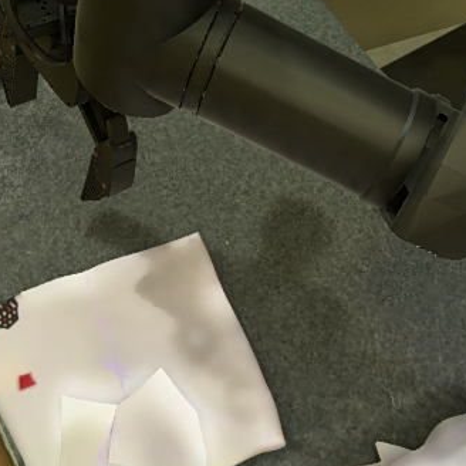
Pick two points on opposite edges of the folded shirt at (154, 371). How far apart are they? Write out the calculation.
Actual size ~ 23.1 cm
Edge pixels: (11, 436), (244, 332)
Apparent size = sqrt((244 - 11)**2 + (436 - 332)**2) = 255 px
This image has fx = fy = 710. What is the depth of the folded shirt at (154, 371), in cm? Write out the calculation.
Distance from the camera = focal length * actual size / apparent size = 710 * 23.1 / 255 = 64.3 cm
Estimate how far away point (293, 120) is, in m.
0.43
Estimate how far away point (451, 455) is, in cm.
56.0
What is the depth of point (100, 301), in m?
0.70
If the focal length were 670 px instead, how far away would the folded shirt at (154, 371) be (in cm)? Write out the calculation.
Distance from the camera = focal length * actual size / apparent size = 670 * 23.1 / 255 = 60.7 cm
